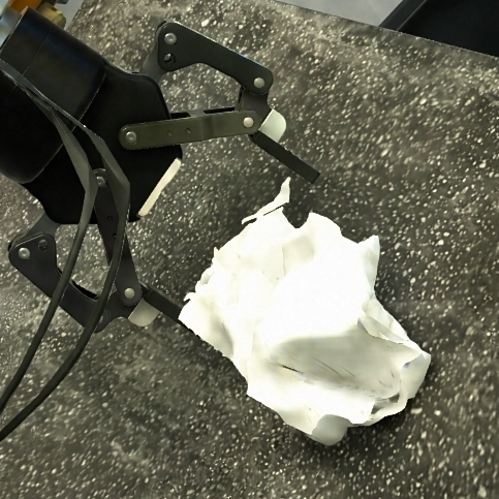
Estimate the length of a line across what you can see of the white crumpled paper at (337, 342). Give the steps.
True span ≈ 11.8 cm
Opposite edges: (237, 234), (401, 411)
Span in the image = sqrt((401 - 237)^2 + (411 - 234)^2) = 241 px
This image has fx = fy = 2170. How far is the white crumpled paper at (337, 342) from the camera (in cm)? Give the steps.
Depth = focal length * true span / span in the image = 2170 * 11.8 / 241 = 106.2 cm
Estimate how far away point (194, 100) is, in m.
1.24
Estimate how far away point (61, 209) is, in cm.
103.6
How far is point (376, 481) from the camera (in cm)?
99.5
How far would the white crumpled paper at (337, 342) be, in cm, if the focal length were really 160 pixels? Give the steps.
Depth = focal length * true span / span in the image = 160 * 11.8 / 241 = 7.8 cm
